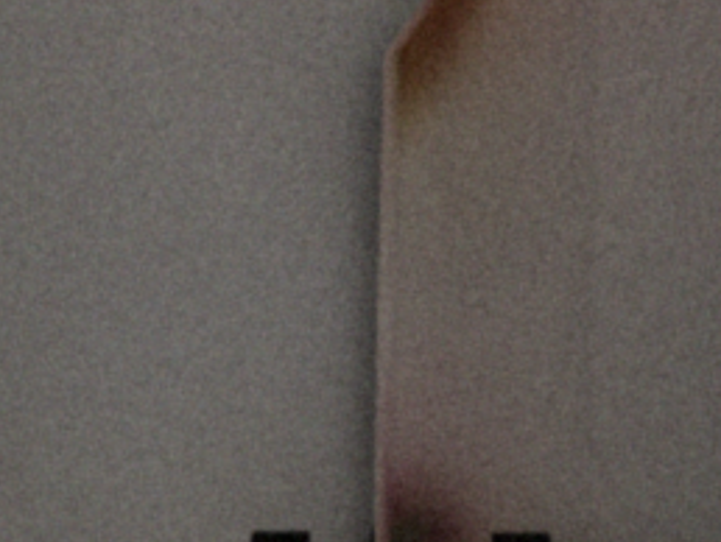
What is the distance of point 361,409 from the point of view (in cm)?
18.0

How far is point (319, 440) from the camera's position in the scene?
0.180m

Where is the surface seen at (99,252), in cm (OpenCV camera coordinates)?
(-5.1, -0.4, 17.4)

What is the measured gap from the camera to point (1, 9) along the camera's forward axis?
0.169 m

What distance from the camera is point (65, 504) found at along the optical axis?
0.584 feet

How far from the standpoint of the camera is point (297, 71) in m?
0.172

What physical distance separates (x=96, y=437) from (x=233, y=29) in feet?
0.281

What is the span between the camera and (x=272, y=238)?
6.90 inches

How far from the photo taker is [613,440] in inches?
6.77

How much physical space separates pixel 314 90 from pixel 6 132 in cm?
5.9

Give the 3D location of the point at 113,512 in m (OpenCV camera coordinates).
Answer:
(-0.050, 0.049, 0.179)

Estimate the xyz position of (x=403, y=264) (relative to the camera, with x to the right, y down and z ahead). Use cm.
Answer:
(0.8, -0.1, 16.4)

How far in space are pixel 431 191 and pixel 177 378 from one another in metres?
0.064

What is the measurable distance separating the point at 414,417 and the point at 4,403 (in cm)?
8.1

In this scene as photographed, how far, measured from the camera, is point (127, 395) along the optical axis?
0.177 meters

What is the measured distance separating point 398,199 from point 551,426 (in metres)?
0.055

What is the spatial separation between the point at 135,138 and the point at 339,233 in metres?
0.044

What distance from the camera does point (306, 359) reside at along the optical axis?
0.584 ft
